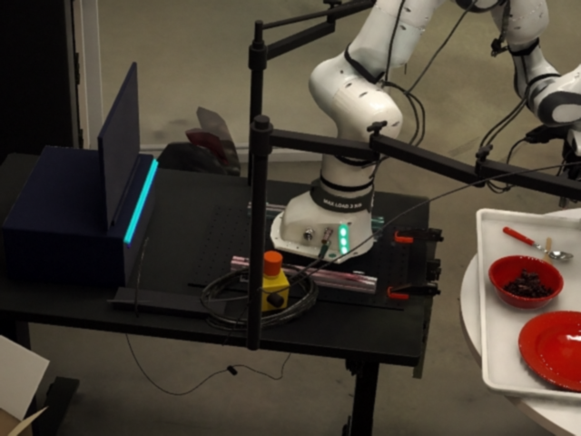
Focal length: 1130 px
Find the real distance, not the image one, between the metal spoon at (511,232) and the spot at (317,376). In meters, please. Leave out the unit.

0.90

Find the real distance, not the image one, between the dark box at (72,227) and the spot at (241,411). In meters, please. Leave out the unit.

1.10

Find the real distance, not the image one, between the spot at (195,323) and the spot at (63,371). In meters, please. Leave out the unit.

1.17

